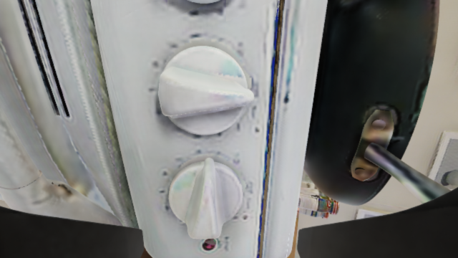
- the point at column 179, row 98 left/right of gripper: Left.
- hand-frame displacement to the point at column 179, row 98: Left: 0.8 inches, up: 2.6 inches, forward: 0.6 inches.
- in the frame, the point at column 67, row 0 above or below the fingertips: Above.
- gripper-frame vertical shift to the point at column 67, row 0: Up: 4.6 inches.
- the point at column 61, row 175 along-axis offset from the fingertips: 3.1 inches.
